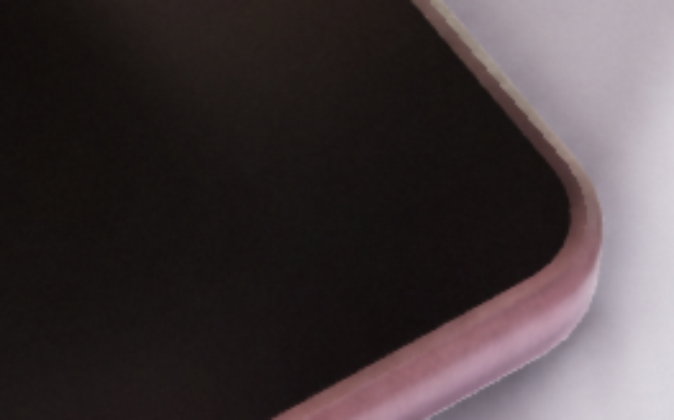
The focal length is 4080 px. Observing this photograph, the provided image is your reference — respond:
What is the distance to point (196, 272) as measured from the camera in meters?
0.467

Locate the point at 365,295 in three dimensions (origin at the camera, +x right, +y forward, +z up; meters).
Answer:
(0.003, 0.466, -0.010)

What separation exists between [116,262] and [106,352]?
0.012 metres

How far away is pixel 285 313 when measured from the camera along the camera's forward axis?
0.464 meters

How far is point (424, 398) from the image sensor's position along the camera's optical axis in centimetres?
46.6

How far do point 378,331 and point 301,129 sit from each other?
0.097 ft

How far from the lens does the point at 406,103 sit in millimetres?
482

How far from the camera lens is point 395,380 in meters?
0.460

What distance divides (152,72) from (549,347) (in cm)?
5.7

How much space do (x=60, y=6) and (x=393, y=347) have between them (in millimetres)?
62

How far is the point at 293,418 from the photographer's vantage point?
456mm

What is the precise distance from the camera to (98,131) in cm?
47.8

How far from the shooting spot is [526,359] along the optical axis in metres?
0.474

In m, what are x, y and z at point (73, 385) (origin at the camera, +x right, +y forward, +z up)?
(-0.030, 0.458, -0.020)

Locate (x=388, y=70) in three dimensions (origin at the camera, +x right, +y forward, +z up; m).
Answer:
(0.006, 0.484, 0.017)

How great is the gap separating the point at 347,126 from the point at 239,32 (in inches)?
0.74

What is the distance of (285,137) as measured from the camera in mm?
478

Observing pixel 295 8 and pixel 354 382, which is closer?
pixel 354 382
